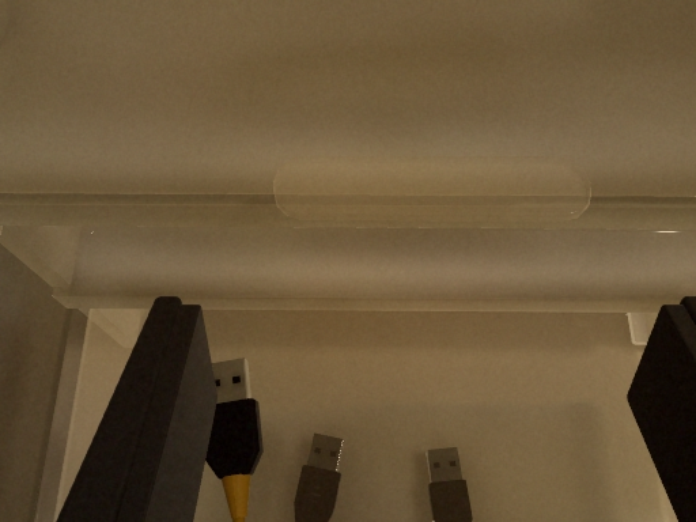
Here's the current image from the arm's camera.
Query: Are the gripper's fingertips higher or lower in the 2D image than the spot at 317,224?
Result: In the 2D image, the gripper's fingertips appear lower than the spot at 317,224.
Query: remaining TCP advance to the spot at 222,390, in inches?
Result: It's 2 inches.
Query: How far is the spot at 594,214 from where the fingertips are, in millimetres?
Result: The spot at 594,214 is 71 millimetres away.
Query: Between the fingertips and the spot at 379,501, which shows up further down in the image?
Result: In the image, the spot at 379,501 appears further down.
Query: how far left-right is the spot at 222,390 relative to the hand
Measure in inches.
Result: 2 inches to the left, approximately.
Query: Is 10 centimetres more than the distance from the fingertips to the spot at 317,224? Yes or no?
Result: yes
